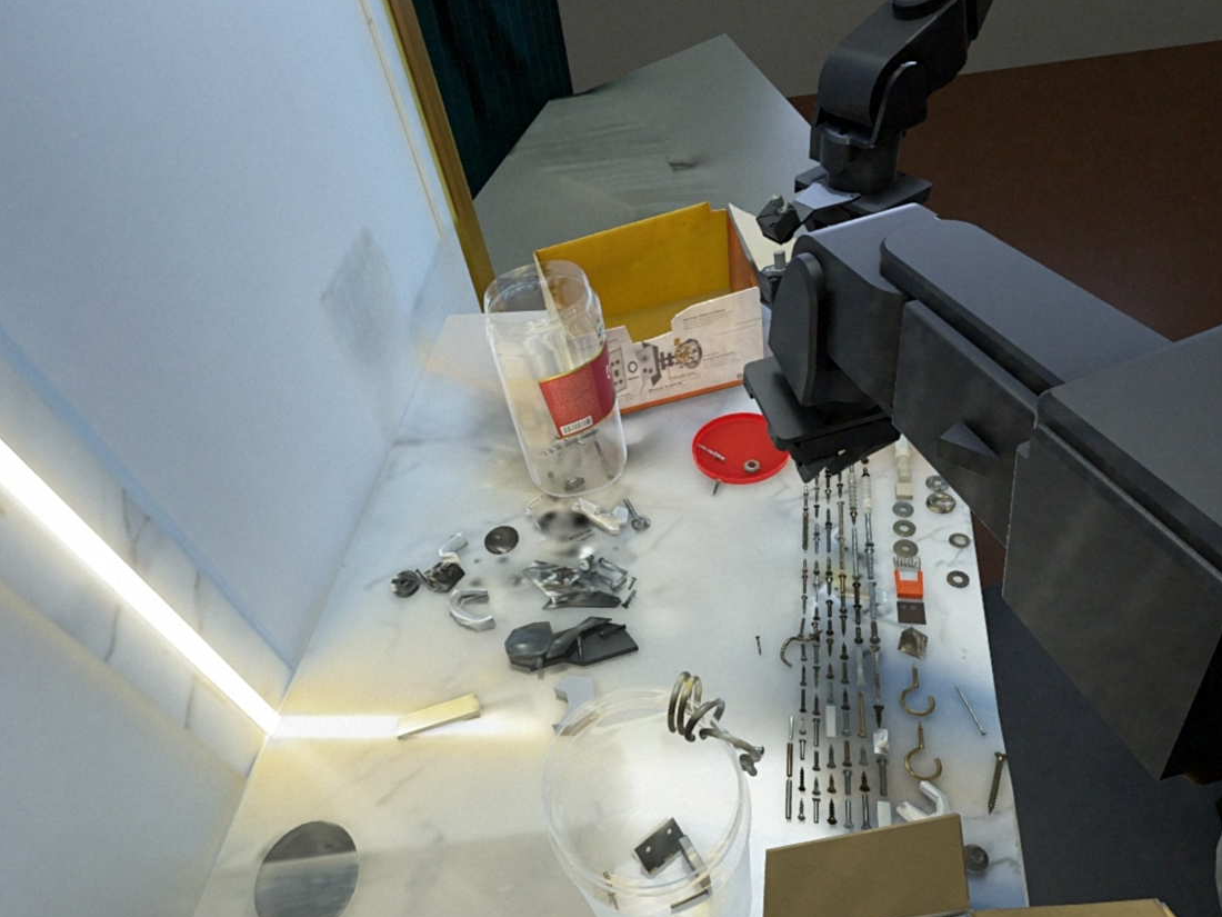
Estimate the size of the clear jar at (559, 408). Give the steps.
Actual size ≈ 24.0 cm
Endpoints: (532, 263), (575, 495)
Apparent size = √((575 − 532)² + (495 − 263)²) = 236 px
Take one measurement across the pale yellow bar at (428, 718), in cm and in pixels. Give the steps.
Actual size ≈ 7.6 cm
Endpoints: (396, 729), (478, 703)
Apparent size = √((478 − 396)² + (729 − 703)²) = 86 px
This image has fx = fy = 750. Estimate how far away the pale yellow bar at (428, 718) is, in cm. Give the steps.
Depth = focal length × actual size / apparent size = 750 × 7.6 / 86 = 66.3 cm
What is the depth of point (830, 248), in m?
0.363
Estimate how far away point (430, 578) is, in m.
0.776
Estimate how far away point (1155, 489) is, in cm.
17.9
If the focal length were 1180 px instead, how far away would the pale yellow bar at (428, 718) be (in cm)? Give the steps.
Depth = focal length × actual size / apparent size = 1180 × 7.6 / 86 = 104.3 cm
